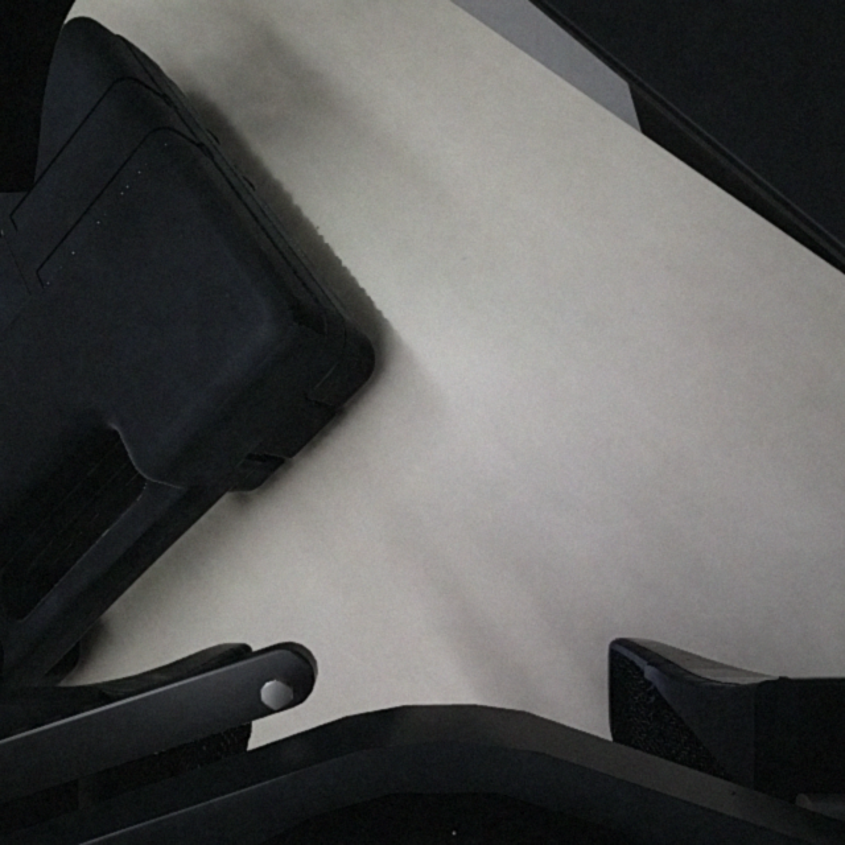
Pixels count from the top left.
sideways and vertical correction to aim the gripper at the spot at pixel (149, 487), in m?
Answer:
Left: 0.100 metres, up: 0.034 metres.
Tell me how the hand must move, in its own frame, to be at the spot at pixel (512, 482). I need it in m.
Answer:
Right: 0.028 metres, up: 0.038 metres, forward: 0.077 metres.
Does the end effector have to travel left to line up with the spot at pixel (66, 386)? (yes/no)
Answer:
Yes.
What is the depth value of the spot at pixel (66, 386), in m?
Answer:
0.243 metres.
